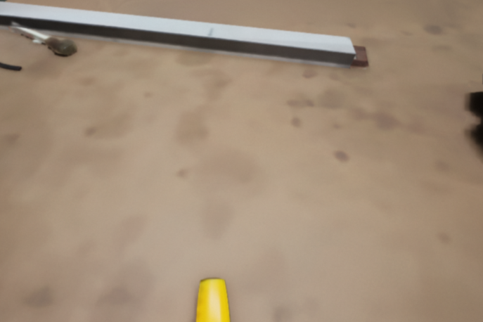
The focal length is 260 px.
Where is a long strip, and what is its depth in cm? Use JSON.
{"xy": [335, 46], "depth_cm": 45.0}
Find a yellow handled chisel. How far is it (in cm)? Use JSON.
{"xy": [209, 306], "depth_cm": 22.9}
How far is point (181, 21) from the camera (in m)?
0.49
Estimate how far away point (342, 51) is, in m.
0.44
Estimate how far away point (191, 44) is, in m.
0.48
